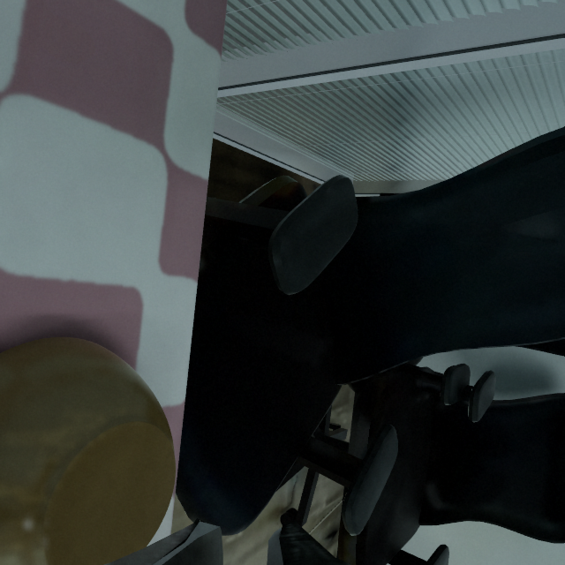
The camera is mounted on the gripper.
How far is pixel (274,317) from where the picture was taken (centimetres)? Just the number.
93.5

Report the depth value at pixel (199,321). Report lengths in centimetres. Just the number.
77.4

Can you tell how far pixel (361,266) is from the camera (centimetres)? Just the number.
104.6

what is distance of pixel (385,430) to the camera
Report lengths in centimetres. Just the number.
102.8

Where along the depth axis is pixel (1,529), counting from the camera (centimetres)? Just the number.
18.0

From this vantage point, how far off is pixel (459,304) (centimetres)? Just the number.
110.6

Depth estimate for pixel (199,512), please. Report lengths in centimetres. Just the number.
87.1

